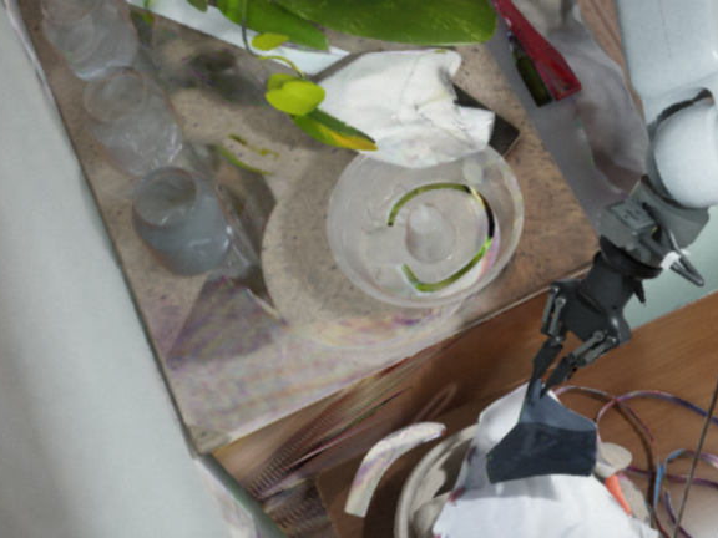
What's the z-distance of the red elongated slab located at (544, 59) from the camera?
6.3 ft
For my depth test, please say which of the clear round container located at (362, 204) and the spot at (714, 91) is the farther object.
The clear round container located at (362, 204)
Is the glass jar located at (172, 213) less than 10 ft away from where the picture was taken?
Yes
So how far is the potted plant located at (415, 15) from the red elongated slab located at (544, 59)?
0.9 ft
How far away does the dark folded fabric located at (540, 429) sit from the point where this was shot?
5.0 ft
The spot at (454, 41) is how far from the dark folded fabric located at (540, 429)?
1.5 ft
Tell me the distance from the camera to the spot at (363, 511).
5.5 ft
